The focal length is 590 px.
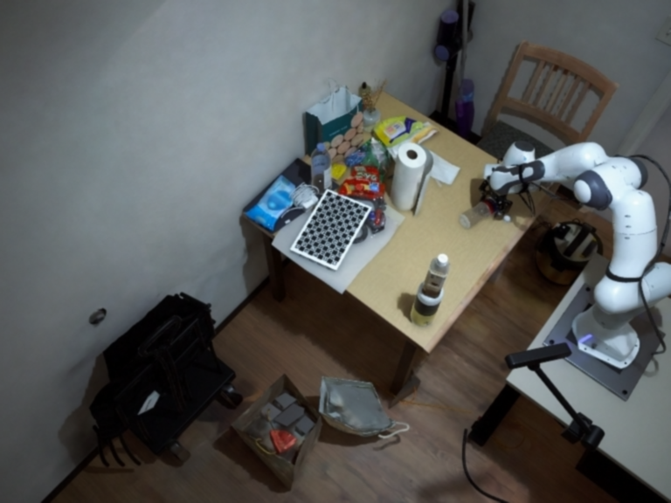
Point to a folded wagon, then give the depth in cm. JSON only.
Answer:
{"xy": [154, 366], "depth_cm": 207.6}

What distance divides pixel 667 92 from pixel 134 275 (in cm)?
230.0

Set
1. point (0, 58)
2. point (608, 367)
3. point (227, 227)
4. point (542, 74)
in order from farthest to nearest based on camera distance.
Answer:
point (542, 74), point (227, 227), point (608, 367), point (0, 58)

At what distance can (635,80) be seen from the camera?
101.68 inches

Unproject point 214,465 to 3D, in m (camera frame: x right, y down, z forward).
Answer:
(-0.532, 0.943, 2.583)

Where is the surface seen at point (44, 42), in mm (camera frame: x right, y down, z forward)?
(-616, -444, 1246)

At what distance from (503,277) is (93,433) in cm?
208.7

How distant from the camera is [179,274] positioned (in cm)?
226.2

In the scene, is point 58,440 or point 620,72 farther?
point 620,72

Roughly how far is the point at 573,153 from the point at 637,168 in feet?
0.580

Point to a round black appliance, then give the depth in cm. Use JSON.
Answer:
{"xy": [562, 250], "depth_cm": 288.3}

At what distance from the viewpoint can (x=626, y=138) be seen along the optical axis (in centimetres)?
280.8

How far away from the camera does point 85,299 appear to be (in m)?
1.876

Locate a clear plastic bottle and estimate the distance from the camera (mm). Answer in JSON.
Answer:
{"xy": [466, 217], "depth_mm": 2269}

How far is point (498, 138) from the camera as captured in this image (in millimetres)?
2919

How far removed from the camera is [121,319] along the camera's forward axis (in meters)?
2.119

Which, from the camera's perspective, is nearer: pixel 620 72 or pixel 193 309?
pixel 193 309

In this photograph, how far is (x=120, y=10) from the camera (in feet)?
4.427

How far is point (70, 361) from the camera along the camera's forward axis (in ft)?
6.611

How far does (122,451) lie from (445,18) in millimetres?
2482
